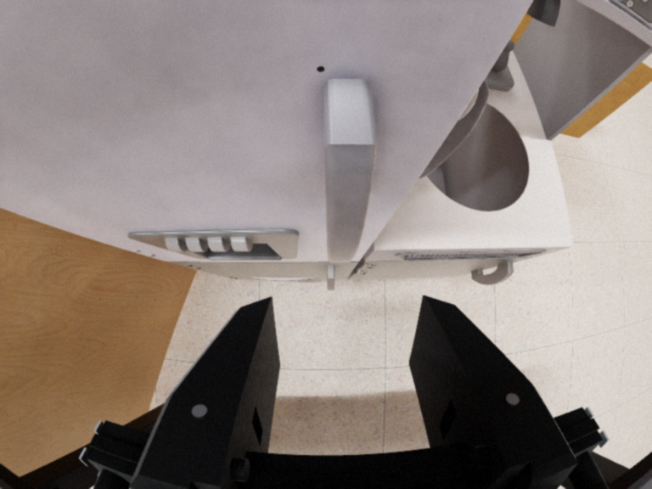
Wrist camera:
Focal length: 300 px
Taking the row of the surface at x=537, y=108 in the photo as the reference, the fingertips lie below it.
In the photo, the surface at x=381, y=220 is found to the right of the gripper.
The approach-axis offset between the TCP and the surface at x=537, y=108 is 29.1 cm.
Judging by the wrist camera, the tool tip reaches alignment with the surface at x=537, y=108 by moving up.
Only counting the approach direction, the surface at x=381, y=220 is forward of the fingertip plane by 10.4 cm.
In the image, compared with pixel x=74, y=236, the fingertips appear lower.
